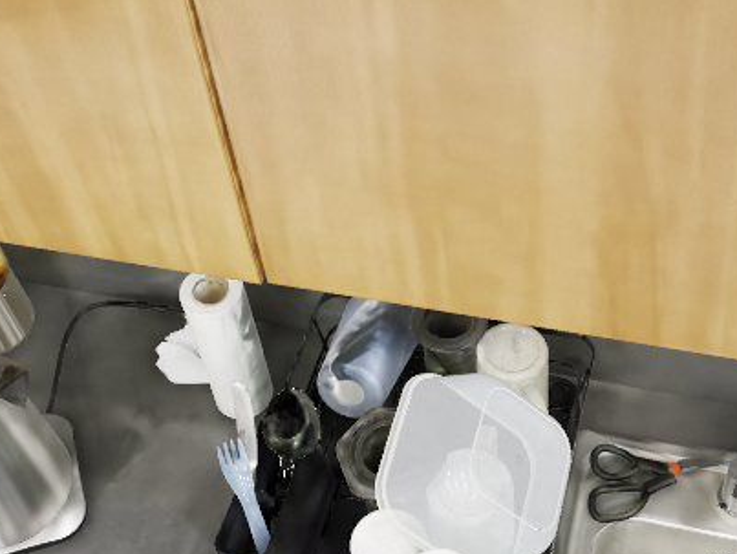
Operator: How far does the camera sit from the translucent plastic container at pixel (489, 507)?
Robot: 107.1 cm
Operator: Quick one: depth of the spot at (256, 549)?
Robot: 118.2 cm
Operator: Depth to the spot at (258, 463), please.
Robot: 120.0 cm
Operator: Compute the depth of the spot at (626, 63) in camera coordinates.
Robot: 61.1 cm
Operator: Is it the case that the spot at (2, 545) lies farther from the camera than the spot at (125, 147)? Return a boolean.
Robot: true
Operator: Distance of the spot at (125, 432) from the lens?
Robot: 139.1 cm
